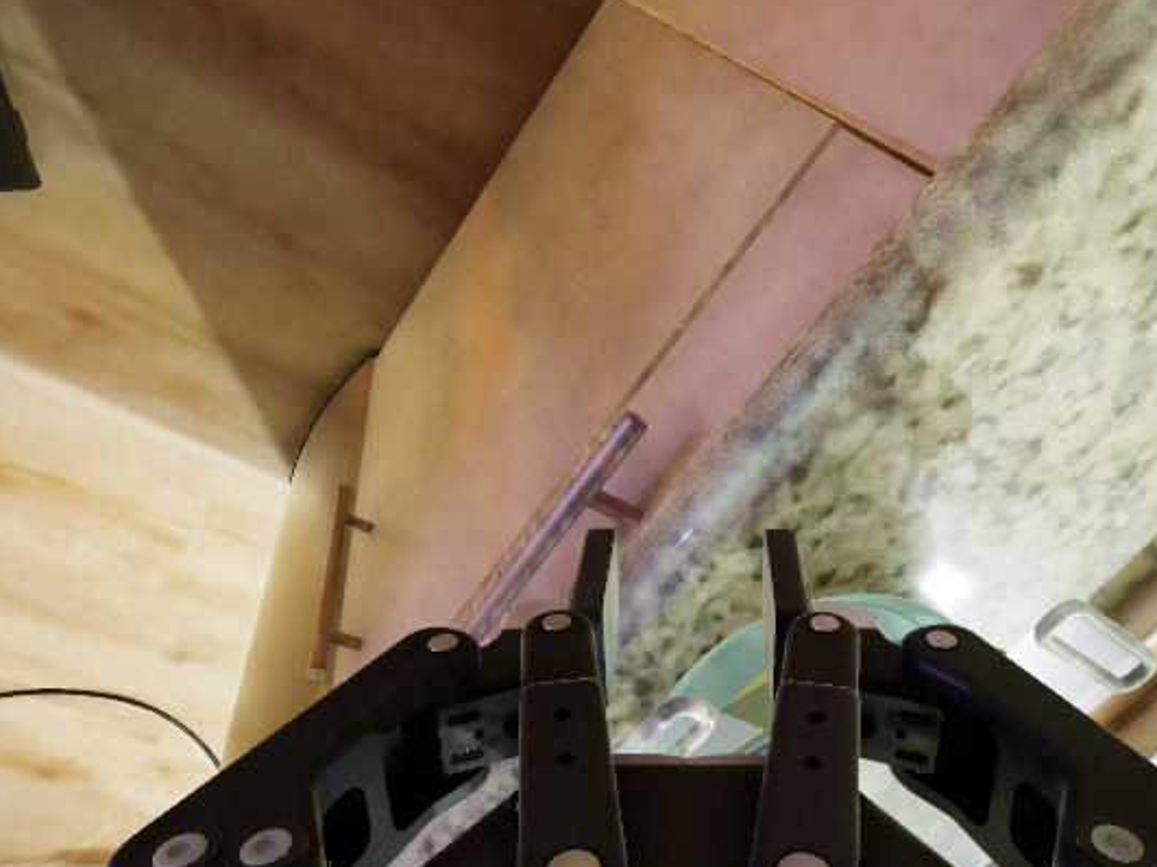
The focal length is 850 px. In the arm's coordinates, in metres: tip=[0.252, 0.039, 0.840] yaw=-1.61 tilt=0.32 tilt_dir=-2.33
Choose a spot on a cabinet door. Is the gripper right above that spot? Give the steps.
Cabinet door: at (600, 292)
Going straight down, the gripper lands at: (489, 37)
Gap right in the picture ≈ 0.025 m
Gap up in the picture ≈ -0.063 m
Picture right, in the arm's axes = (cos(yaw), sin(yaw)) = (cos(-1.61), sin(-1.61)) = (-0.039, -0.999)
Picture up, in the arm's axes = (-sin(yaw), cos(yaw)) = (0.999, -0.039)
Move = gap right × picture right + gap up × picture up = 0.025 × (-0.039, -0.999) + (-0.063) × (0.999, -0.039) = (-0.064, -0.023) m
Goal = tip + move = (0.252, 0.039) + (-0.064, -0.023) = (0.188, 0.016) m
Length of the move = √((-0.064)² + (-0.023)²) = 0.068 m
Lined up (within 0.02 m)? 0.068 ≥ 0.02, so no
